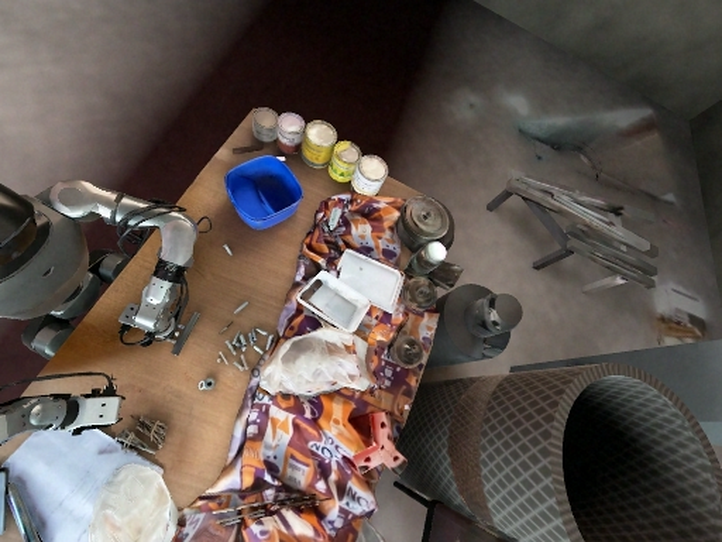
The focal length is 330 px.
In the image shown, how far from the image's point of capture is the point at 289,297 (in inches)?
38.78

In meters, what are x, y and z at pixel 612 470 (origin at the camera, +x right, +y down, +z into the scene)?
(0.782, 0.620, 1.032)

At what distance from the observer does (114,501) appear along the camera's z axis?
2.311 feet

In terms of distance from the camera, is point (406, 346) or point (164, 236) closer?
point (164, 236)

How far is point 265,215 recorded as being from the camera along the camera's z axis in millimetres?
1077

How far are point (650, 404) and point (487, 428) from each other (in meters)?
0.437

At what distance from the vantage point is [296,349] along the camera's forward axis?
917mm

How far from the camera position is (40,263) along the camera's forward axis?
0.590 meters

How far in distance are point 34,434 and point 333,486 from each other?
69.6 centimetres

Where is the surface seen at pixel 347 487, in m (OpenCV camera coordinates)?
(-0.035, 0.568, 0.872)

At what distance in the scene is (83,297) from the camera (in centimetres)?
87.7

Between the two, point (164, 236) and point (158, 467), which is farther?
point (158, 467)

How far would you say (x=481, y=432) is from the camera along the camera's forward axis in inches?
37.12

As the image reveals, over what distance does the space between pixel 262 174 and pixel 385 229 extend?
1.481 ft

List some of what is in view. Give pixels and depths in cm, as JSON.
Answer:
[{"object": "white box lid", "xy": [371, 273], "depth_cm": 109.4}, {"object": "red plastic fitting", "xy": [382, 422], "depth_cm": 89.9}, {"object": "white plastic bag", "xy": [334, 359], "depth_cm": 94.1}]

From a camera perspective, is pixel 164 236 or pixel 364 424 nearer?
pixel 164 236

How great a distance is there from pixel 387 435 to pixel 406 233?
2.065ft

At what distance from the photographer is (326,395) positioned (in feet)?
2.978
